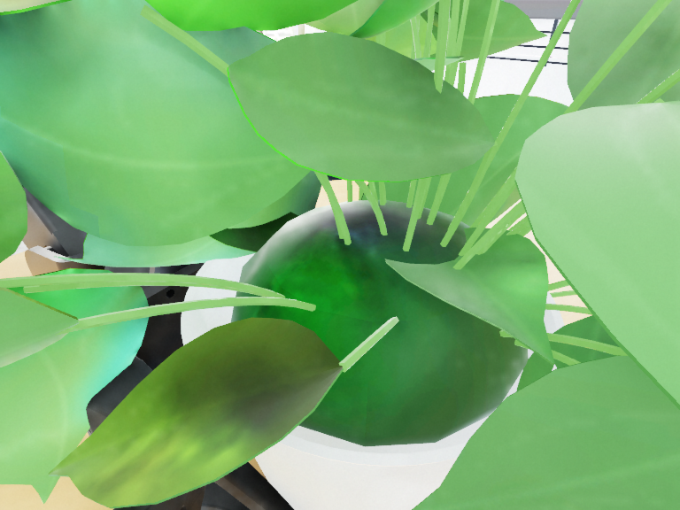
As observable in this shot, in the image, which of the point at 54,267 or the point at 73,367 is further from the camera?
the point at 54,267

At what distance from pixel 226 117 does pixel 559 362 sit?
0.325 feet

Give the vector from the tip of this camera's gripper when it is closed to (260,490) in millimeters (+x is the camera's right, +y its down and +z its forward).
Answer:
(-36, 13, 9)

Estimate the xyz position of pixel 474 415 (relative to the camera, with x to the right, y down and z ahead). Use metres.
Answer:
(0.032, 0.038, 0.097)

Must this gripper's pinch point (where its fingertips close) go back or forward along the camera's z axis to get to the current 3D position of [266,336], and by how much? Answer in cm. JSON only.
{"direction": "back", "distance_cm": 4.1}

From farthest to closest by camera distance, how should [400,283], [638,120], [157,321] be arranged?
1. [157,321]
2. [400,283]
3. [638,120]

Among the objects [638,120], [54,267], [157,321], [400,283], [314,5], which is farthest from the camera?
[54,267]

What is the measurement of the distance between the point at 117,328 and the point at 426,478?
0.302ft

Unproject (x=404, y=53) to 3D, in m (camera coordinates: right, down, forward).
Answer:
(0.022, -0.070, 0.142)

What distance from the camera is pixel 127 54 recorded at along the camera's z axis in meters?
0.073

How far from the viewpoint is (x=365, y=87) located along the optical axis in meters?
0.063

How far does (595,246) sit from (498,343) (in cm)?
7.2

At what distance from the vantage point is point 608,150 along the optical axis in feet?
0.137

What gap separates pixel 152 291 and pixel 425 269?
4.67 inches

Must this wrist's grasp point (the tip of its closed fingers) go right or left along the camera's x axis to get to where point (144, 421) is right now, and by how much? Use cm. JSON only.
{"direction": "left", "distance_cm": 4.5}

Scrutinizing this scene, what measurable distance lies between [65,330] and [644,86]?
107 millimetres

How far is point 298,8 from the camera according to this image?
7.2 centimetres

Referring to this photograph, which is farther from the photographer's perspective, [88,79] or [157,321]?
[157,321]

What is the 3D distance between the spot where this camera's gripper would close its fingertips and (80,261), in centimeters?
10.2

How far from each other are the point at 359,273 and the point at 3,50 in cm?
8.1

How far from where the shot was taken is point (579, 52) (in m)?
0.080

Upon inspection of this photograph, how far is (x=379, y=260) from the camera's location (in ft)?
0.329

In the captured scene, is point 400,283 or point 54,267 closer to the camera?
point 400,283

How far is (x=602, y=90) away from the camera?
0.260 ft

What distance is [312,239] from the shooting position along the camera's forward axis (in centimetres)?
11.1

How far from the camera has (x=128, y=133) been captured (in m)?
0.081

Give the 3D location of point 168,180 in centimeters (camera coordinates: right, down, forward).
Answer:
(-3.7, -1.6, 8.8)
